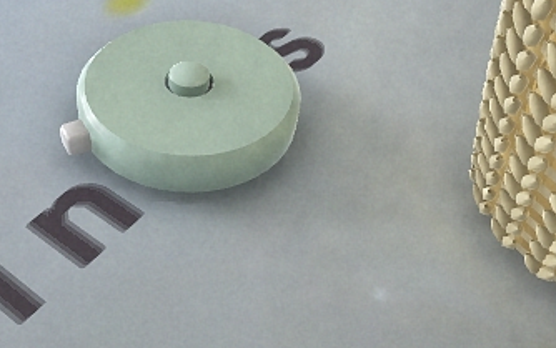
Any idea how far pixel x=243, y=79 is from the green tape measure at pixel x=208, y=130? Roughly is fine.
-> 2 cm
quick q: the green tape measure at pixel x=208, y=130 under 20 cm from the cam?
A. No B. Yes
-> B
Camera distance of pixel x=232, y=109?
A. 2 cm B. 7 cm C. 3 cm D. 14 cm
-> D
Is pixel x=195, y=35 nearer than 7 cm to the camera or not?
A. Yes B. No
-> B
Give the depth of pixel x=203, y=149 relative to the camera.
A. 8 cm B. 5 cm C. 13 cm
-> C
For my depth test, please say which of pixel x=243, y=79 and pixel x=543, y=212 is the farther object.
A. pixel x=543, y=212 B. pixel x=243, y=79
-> B
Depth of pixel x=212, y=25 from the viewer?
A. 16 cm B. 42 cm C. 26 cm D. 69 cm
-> A
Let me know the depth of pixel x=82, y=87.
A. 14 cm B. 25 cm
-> A
